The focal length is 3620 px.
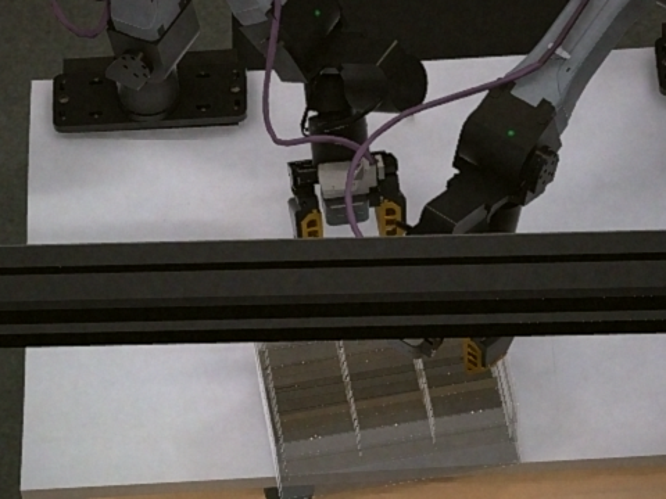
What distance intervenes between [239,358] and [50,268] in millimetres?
1728

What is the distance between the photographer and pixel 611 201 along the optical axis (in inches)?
142.34

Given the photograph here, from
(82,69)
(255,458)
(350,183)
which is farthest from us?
(82,69)

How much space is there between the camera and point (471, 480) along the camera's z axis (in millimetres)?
3457

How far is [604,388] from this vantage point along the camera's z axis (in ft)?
11.439

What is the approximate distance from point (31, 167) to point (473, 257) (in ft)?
6.299

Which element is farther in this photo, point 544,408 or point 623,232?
point 544,408

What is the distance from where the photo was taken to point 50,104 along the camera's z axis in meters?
3.721

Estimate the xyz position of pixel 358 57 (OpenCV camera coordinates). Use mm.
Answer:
(24, -182, 3422)

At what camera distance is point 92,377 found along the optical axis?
3525 millimetres

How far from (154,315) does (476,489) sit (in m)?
1.680

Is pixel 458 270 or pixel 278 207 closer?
pixel 458 270

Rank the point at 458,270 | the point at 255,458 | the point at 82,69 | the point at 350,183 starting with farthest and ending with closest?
the point at 82,69, the point at 255,458, the point at 350,183, the point at 458,270

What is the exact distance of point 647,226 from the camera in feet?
11.794

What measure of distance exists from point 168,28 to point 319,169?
232 millimetres

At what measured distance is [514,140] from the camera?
3.203 metres

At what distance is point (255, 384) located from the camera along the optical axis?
138.28 inches

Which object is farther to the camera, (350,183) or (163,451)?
(163,451)

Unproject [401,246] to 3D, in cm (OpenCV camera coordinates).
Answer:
(3.4, -0.2, 180.0)

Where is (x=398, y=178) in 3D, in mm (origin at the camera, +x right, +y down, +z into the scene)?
(66, -72, 3648)

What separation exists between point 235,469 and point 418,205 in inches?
13.93

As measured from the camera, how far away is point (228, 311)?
1.794 meters

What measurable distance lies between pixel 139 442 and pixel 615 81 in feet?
2.089
